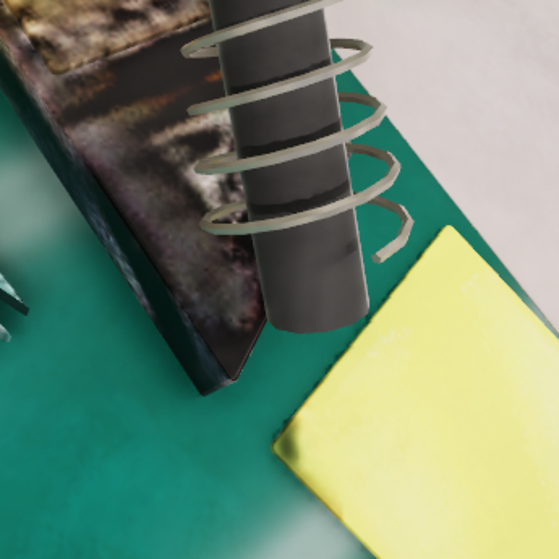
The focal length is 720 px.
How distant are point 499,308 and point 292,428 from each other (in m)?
0.078

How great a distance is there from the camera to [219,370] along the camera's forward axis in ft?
0.530

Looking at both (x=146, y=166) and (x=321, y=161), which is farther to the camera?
(x=146, y=166)

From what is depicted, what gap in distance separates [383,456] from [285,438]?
0.027 m

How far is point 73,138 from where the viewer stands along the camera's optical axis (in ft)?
0.527

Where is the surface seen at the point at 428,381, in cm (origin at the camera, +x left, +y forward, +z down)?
(-3.9, 20.4, 2.6)

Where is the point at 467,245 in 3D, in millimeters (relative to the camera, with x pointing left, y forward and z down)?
(-55, 226, -11)

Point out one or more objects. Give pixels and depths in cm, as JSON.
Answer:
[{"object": "soldering iron stand", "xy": [201, 237], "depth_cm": 16.7}]

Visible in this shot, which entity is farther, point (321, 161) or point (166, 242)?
point (166, 242)

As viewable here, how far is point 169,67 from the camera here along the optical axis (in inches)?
7.00

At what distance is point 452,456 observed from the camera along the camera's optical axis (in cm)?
20.0

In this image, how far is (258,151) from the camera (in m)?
0.137

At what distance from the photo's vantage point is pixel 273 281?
0.148 m

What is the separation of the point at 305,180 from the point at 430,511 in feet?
0.324

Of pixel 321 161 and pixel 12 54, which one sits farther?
pixel 12 54

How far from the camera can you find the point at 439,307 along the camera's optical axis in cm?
21.4

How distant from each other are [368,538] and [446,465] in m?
0.030

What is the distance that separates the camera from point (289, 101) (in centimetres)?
13.1
